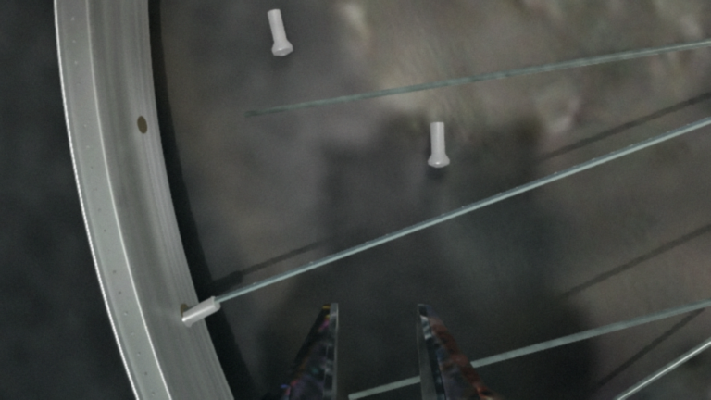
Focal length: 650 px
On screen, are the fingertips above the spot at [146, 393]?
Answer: yes
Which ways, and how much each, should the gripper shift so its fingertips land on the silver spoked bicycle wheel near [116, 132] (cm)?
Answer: left: 6.3 centimeters; up: 1.8 centimeters; forward: 4.7 centimeters
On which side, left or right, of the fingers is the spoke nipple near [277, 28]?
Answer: left
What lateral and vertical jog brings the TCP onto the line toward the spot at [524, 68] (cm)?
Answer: right: 3.4 centimeters; up: 3.4 centimeters
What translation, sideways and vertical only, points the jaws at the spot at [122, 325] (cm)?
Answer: left: 6.0 centimeters; down: 2.3 centimeters
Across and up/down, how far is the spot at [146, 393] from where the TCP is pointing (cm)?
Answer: left: 5.4 centimeters; down: 3.7 centimeters
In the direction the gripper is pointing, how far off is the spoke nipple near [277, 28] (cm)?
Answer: about 8.0 centimeters
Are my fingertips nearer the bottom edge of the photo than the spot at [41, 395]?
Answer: no
